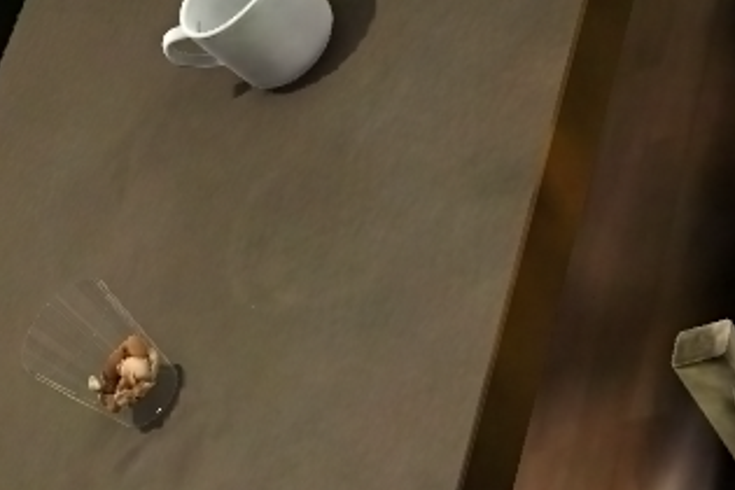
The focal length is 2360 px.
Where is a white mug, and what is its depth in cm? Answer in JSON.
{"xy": [243, 24], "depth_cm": 158.5}
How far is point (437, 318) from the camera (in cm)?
139.1
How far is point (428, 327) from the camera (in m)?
1.39
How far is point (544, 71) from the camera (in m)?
1.45
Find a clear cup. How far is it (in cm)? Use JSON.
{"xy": [87, 355], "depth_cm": 147.5}
